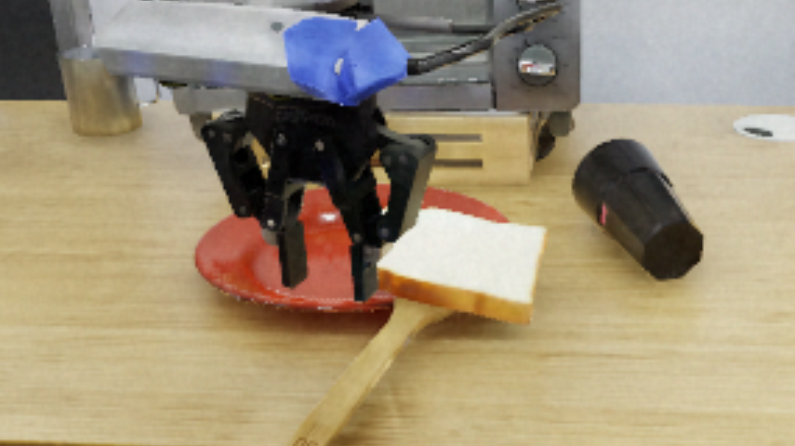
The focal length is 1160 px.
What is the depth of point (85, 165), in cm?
118.8
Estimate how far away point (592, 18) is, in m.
1.497
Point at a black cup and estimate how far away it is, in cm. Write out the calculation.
Pixel: (637, 204)
Opposite edges: (610, 239), (669, 181)
Apparent span = sqrt((669 - 610)^2 + (239 - 181)^2) = 83 px
True span: about 6.5 cm
Depth = focal length * true span / apparent span = 1160 * 6.5 / 83 = 90.8 cm
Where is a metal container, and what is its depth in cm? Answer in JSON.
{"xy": [107, 101], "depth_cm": 125.2}
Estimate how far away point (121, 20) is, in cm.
55.9
